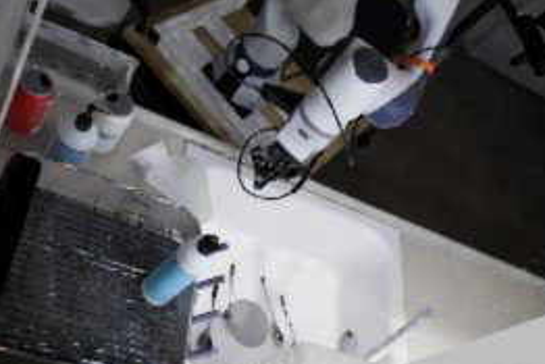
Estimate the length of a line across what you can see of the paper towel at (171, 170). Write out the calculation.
Real size ~ 16.9 cm
Edge pixels: (145, 149), (212, 203)
Size in the image = sqrt((212 - 145)**2 + (203 - 149)**2) = 86 px
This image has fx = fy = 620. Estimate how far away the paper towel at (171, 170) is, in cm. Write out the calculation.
Depth = focal length * real size / size in the image = 620 * 16.9 / 86 = 121.8 cm
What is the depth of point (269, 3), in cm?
137.1
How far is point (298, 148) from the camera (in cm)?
103.5
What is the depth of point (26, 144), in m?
1.078
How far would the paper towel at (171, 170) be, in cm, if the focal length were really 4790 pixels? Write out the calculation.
Depth = focal length * real size / size in the image = 4790 * 16.9 / 86 = 941.3 cm
